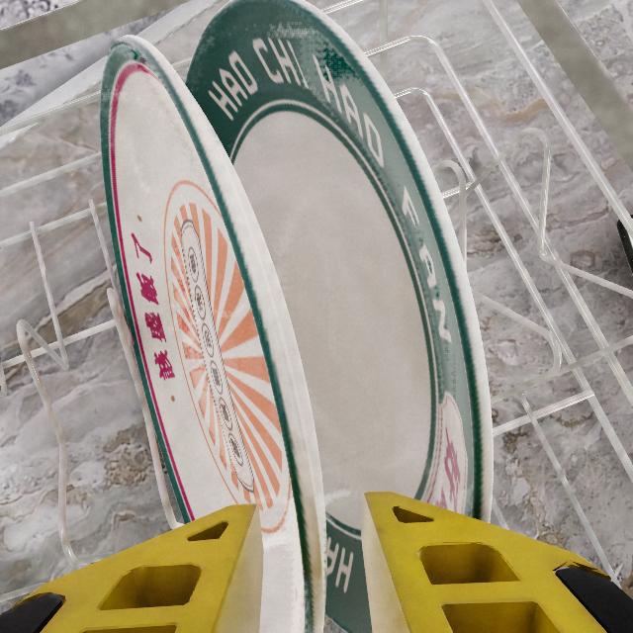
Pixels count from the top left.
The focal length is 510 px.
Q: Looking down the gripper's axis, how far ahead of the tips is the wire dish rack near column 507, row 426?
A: Around 10.0cm to go.
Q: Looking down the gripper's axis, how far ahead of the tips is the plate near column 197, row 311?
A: Around 8.5cm to go.
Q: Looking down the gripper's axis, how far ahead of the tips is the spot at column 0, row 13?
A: Around 26.8cm to go.
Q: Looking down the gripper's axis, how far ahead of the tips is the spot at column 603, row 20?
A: Around 26.8cm to go.
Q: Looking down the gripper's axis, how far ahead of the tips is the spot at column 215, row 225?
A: Around 6.3cm to go.
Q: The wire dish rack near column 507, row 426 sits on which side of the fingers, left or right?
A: Right for the wire dish rack near column 507, row 426.
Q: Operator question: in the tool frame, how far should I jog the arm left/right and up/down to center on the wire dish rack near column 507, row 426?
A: It's 8.3cm right and 5.6cm down.
